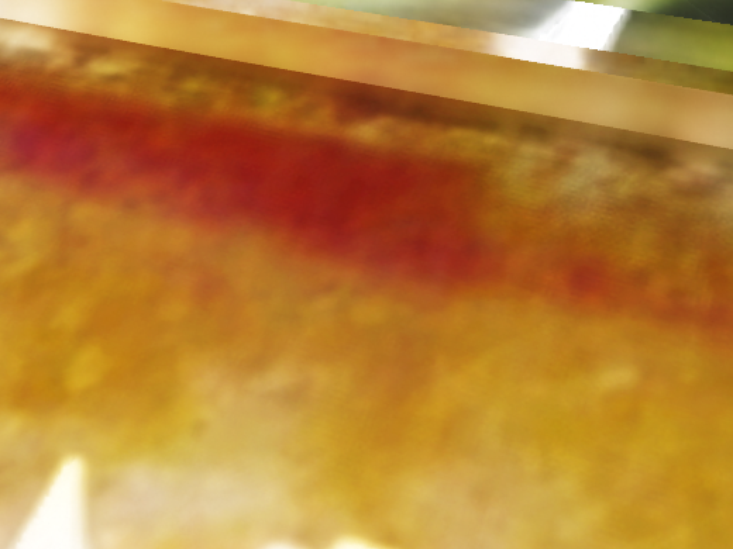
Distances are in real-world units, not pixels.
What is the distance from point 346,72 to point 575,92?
0.168ft

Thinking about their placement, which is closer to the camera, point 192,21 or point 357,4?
point 357,4

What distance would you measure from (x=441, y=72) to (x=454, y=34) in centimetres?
3.8

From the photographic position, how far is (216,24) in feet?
0.675

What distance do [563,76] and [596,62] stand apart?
3.1 cm

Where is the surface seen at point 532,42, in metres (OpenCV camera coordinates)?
(0.027, -0.038, 0.157)

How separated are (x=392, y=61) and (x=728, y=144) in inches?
2.78

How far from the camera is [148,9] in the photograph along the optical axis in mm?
208

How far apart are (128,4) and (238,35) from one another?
0.026 m

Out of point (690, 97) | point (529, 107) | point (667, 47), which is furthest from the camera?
point (529, 107)

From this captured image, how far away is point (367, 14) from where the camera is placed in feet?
0.536

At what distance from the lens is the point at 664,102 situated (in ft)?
0.606

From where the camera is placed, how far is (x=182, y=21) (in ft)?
0.685

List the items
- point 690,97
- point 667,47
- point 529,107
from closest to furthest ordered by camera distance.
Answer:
point 667,47 → point 690,97 → point 529,107

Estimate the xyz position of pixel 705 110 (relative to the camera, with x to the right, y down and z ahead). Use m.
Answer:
(0.065, -0.032, 0.183)

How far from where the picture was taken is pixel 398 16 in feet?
0.531

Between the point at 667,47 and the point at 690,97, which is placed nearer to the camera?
the point at 667,47

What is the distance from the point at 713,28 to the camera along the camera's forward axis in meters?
0.154

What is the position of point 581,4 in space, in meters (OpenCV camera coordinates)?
(0.036, -0.045, 0.159)

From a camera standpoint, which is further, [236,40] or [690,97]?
[236,40]

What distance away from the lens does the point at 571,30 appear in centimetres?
15.7

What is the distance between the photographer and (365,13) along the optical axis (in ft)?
0.535
